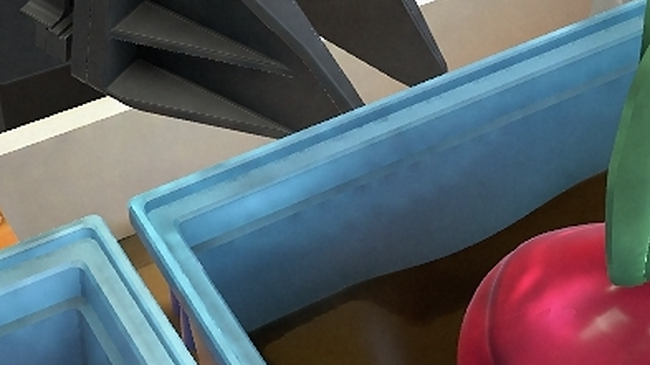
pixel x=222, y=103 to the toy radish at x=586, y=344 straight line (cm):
15.3
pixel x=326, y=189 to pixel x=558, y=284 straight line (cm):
4.9
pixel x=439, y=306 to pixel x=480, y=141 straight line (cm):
3.7
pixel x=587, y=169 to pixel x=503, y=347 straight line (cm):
7.5
